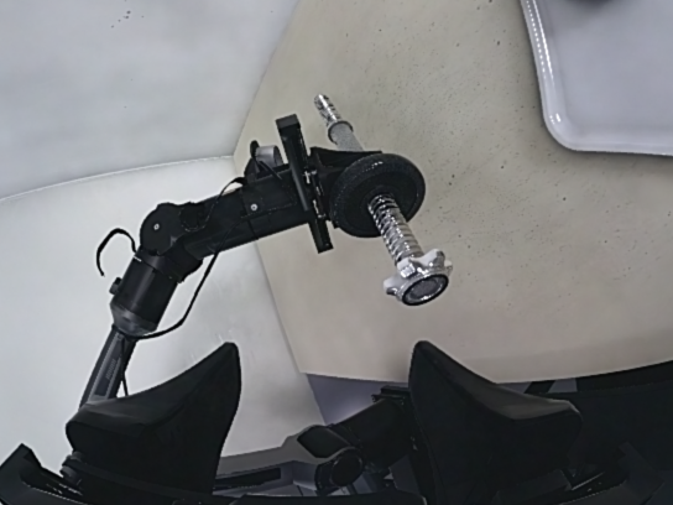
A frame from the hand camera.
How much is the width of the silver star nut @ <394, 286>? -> 5 centimetres
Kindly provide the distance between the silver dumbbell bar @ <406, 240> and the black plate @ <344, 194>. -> 7 centimetres
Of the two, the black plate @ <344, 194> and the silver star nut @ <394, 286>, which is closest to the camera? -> the silver star nut
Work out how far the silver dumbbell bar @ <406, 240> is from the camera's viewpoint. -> 23 centimetres
